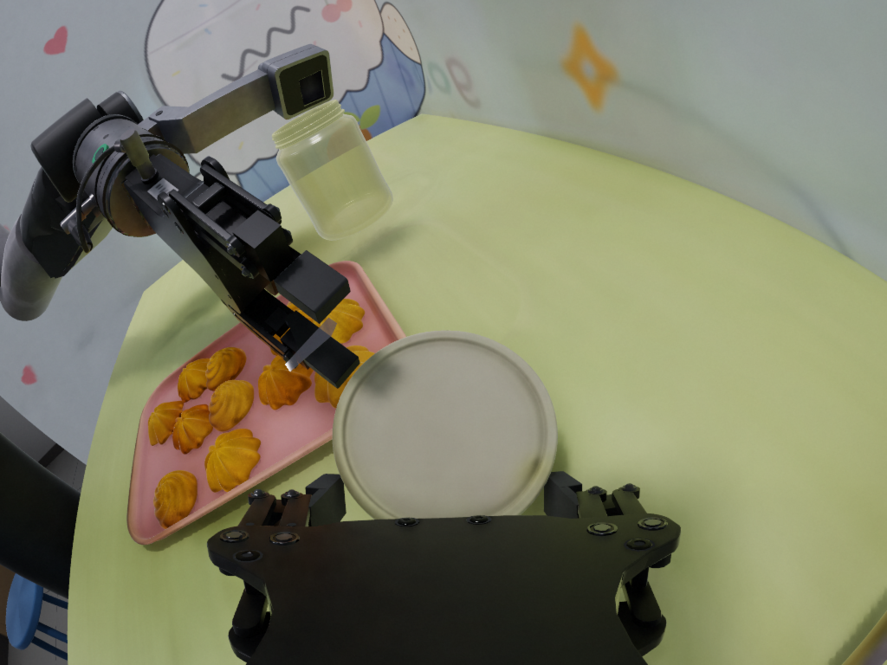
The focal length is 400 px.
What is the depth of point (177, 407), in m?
0.274
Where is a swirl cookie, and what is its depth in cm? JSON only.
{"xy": [171, 491], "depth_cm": 19.7}
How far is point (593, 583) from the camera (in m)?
0.047
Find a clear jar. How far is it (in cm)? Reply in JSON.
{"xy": [320, 146], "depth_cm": 31.0}
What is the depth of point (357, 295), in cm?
29.2
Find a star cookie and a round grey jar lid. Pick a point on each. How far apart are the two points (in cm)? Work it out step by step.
Star cookie: pixel (189, 435), depth ~ 23.5 cm
Round grey jar lid: pixel (443, 392), depth ~ 14.3 cm
Offset in the image plane ~ 18.2 cm
Depth offset = 23.5 - 14.3 = 9.2 cm
Distance = sqrt(offset in the image plane**2 + depth offset**2) = sqrt(18.2**2 + 9.2**2) = 20.4 cm
